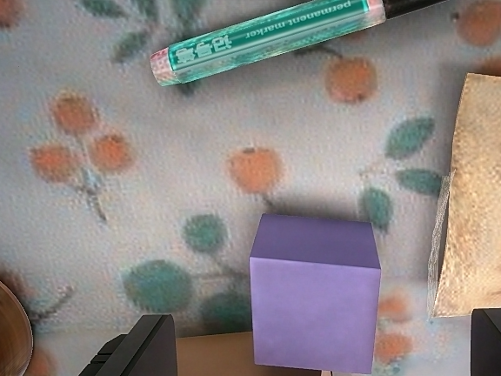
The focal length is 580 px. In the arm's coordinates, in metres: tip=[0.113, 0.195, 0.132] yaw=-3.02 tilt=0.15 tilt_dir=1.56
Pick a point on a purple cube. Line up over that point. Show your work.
Purple cube: pixel (306, 310)
Spot straight below the gripper: (324, 188)
Gap right in the image ≈ -0.007 m
Gap up in the image ≈ -0.035 m
Image right, in the arm's axes = (cos(yaw), sin(yaw)) = (cos(-3.02), sin(-3.02)) = (-0.993, -0.121)
Image up, in the arm's axes = (-sin(yaw), cos(yaw)) = (0.121, -0.993)
Move = gap right × image right + gap up × image up = -0.007 × (-0.993, -0.121) + (-0.035) × (0.121, -0.993) = (0.003, 0.036) m
Target = tip + move = (0.113, 0.195) + (0.003, 0.036) = (0.116, 0.231) m
Distance to move = √(0.003² + 0.036²) = 0.036 m
Lined up already (within 0.02 m)? 0.036 ≥ 0.02, so no
